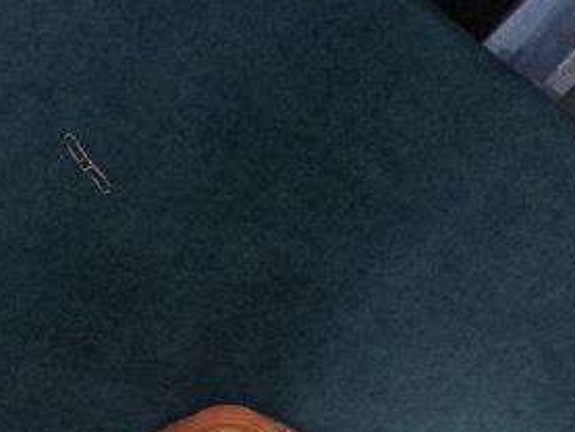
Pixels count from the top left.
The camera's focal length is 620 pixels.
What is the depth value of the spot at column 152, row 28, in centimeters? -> Roughly 43.0 centimeters.
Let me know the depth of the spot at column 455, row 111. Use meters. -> That's 0.439 meters.
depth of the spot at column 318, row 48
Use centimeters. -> Roughly 43.8 centimeters from the viewpoint.
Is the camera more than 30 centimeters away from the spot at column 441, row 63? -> Yes.
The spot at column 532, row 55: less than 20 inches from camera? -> No.
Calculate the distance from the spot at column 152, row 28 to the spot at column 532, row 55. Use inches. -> Straight line: 21.8 inches.
